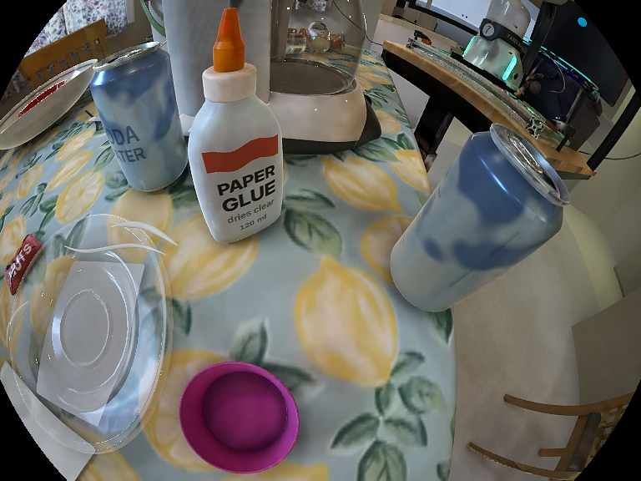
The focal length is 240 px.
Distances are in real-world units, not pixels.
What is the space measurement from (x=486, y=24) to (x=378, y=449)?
30.19 inches

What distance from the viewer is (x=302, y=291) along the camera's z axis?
0.511ft

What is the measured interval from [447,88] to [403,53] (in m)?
0.20

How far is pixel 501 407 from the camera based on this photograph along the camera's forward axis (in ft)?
2.40

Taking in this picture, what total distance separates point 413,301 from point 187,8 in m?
0.28

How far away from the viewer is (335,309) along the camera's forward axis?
0.15 meters

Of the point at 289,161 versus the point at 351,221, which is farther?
the point at 289,161

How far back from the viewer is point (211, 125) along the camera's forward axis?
9.2 cm

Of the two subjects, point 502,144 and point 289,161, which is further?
point 289,161

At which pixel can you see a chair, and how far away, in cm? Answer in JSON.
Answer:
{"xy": [507, 397], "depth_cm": 74.2}

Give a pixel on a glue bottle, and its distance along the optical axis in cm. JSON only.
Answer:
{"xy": [251, 202], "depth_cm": 14.2}

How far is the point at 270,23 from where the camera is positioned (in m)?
0.13

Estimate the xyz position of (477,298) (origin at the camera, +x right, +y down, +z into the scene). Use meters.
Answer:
(0.830, 0.306, 1.057)

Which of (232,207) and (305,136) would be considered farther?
(305,136)

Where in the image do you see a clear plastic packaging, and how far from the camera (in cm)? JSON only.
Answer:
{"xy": [103, 304], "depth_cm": 11.6}

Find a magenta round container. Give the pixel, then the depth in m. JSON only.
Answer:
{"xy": [243, 427], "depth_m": 0.101}

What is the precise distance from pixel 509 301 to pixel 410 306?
142.5 cm

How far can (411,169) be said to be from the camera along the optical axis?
0.833 ft

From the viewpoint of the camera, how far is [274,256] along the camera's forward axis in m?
0.17

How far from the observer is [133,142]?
0.421 feet

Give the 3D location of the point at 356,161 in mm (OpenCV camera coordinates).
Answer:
(38, -83, 243)
